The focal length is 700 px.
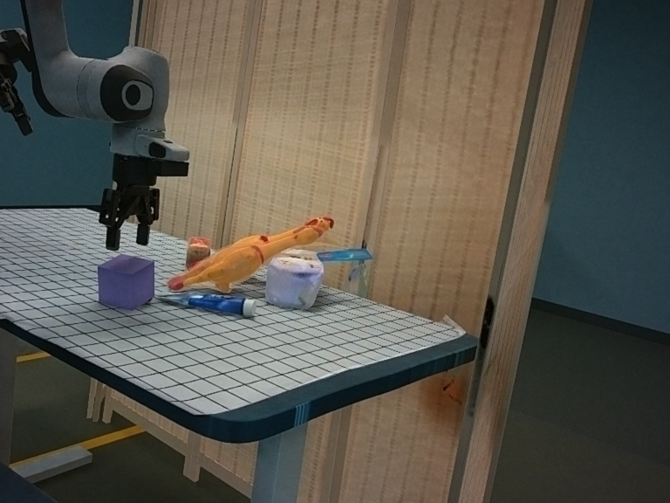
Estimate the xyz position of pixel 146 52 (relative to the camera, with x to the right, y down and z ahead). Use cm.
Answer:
(-30.7, -32.5, 114.1)

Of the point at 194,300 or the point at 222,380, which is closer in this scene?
the point at 222,380

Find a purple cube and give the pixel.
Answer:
(136,278)

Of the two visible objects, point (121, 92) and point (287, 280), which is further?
point (287, 280)

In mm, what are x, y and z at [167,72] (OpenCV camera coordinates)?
(-283, -302, 1175)

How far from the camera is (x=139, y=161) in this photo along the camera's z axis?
3.848 feet

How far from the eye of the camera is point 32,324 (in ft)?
3.53

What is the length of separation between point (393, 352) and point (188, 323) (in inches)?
14.08

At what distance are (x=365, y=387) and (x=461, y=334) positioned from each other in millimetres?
400

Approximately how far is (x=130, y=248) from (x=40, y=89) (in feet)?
2.16

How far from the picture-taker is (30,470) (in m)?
1.96

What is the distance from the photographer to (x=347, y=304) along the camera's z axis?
1487 mm

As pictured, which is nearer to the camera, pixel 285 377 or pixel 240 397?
pixel 240 397

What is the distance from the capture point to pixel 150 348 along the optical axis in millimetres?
1048

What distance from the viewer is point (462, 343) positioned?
52.20 inches

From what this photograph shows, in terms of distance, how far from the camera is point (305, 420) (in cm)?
94.5

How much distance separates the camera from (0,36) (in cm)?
140.6

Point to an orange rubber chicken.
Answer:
(235,271)

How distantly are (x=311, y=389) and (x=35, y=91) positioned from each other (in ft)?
2.10
